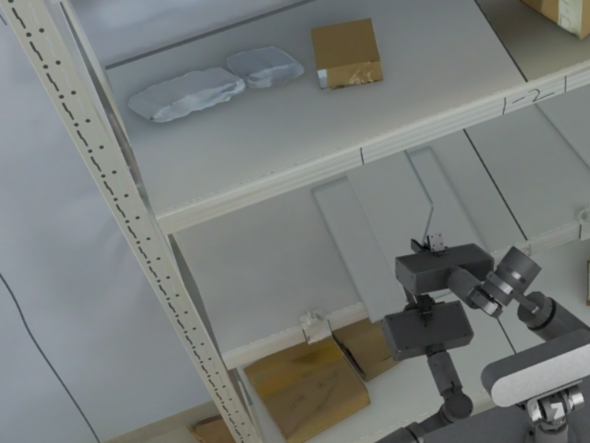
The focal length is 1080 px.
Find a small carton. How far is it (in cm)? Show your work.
Location: (337, 50)
Endpoints: (341, 22), (352, 85)
Apparent span = √((352 - 341)² + (85 - 22)²) = 64 px
Physical span ≈ 12.1 cm
Distance = focal length × physical span / apparent span = 1080 × 12.1 / 64 = 204.2 cm
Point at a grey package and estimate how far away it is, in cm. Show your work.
Location: (165, 104)
Endpoints: (135, 112), (236, 76)
Apparent span = √((236 - 135)² + (112 - 76)²) = 107 px
Physical span ≈ 19.2 cm
Distance = focal length × physical span / apparent span = 1080 × 19.2 / 107 = 193.8 cm
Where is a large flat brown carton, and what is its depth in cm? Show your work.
Location: (331, 392)
Endpoints: (265, 410), (348, 362)
Apparent span = √((348 - 265)² + (410 - 362)²) = 96 px
Physical span ≈ 24.6 cm
Distance = focal length × physical span / apparent span = 1080 × 24.6 / 96 = 276.8 cm
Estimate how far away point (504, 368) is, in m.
1.36
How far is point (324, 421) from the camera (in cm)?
275.9
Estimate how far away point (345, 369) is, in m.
2.80
